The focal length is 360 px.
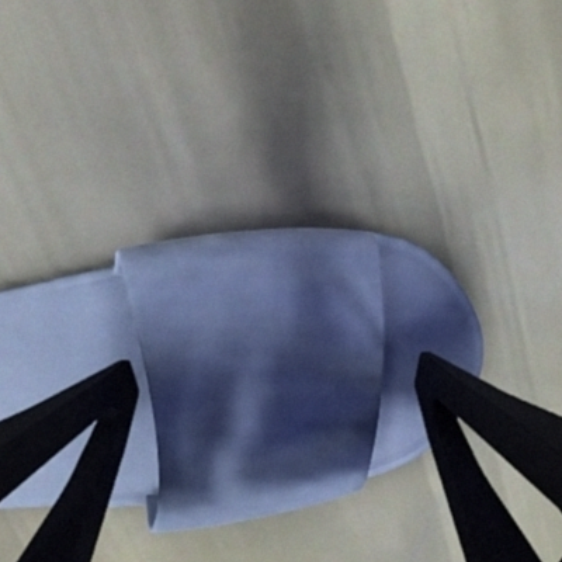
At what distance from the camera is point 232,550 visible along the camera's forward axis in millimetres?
159

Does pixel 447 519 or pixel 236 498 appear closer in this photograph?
pixel 236 498

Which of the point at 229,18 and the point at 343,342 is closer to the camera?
the point at 343,342

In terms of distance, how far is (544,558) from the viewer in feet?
0.506

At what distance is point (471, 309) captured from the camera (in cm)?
13.1

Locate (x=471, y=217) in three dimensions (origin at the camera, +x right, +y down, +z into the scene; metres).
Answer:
(0.074, -0.024, 0.138)

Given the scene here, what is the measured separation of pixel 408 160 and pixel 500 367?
92 mm

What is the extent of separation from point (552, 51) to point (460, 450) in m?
0.142

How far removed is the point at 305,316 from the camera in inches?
3.94

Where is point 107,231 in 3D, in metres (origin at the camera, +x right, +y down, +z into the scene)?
(-0.066, -0.018, 0.143)

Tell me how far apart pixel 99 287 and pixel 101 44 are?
8.6 centimetres

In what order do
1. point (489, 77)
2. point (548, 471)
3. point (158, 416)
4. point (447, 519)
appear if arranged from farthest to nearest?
point (447, 519), point (489, 77), point (158, 416), point (548, 471)

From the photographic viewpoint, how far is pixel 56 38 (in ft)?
0.445

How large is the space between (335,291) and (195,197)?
70mm

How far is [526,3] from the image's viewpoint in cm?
12.8

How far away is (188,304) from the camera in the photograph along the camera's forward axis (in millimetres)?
96

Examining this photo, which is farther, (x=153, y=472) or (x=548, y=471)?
(x=153, y=472)

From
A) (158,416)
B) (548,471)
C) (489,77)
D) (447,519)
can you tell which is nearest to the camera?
(548,471)

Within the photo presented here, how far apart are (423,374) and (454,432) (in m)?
0.018

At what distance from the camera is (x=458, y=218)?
0.452ft

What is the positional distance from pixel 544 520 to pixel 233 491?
14.8cm

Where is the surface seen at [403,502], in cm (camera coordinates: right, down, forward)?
(5.5, 10.0, 15.3)

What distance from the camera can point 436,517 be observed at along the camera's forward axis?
0.154 m
